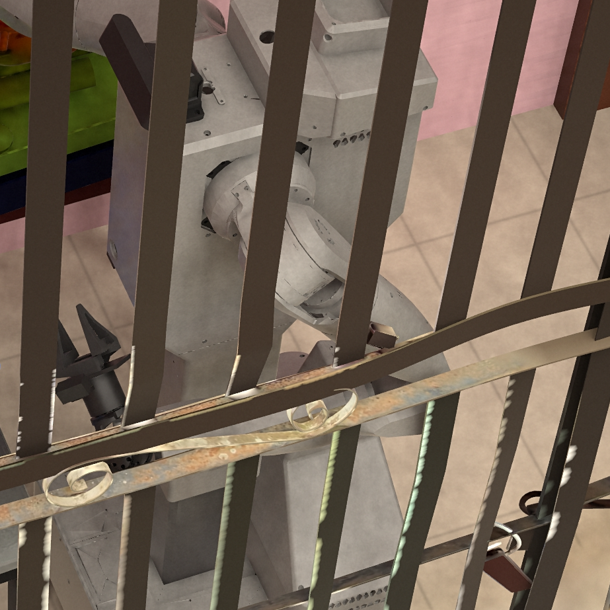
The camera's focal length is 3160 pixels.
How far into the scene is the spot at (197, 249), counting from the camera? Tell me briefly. Approximately 4.40 m.
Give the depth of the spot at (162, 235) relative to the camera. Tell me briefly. I'd estimate 3.90 m.
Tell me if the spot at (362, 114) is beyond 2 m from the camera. yes
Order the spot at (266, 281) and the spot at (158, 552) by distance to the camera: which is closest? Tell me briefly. The spot at (266, 281) sits closer.
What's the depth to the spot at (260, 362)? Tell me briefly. It's about 4.21 m away.
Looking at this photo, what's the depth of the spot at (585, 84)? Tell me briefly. Close to 4.01 m.
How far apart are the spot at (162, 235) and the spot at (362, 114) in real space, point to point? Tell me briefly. Around 0.45 m.
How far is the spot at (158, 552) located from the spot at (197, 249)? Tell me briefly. roughly 0.88 m
